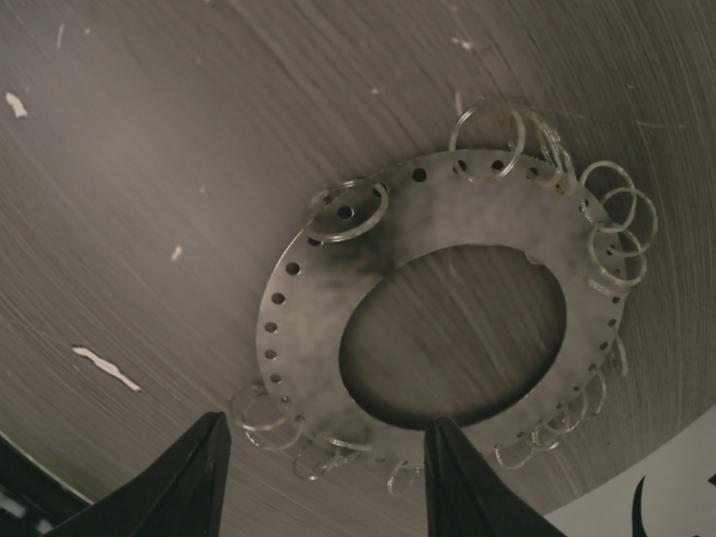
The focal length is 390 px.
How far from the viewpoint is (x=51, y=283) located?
0.118 meters

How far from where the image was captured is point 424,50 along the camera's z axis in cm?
9.3

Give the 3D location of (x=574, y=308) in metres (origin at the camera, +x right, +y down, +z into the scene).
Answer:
(0.079, 0.015, 0.125)

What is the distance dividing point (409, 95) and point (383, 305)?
0.068 m

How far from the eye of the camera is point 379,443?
152 mm

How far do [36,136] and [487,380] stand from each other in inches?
7.65

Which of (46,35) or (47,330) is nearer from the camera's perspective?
(46,35)

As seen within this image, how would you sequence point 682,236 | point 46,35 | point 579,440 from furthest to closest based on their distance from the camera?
1. point 579,440
2. point 682,236
3. point 46,35

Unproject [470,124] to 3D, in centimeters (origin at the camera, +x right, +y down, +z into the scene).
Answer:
(3.3, -4.1, 10.3)

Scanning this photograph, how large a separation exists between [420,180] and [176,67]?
78 millimetres

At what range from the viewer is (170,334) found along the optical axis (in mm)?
131

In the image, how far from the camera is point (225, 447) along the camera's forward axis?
9.5 cm

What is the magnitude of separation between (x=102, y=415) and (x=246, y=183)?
0.144m

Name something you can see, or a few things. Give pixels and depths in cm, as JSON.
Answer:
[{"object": "flat metal ring", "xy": [320, 388], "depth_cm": 13.4}]

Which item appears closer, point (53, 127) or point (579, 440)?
point (53, 127)

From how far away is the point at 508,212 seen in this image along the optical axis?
0.107 metres

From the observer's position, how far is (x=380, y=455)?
0.511 feet

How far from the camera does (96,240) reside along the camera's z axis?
11.2cm
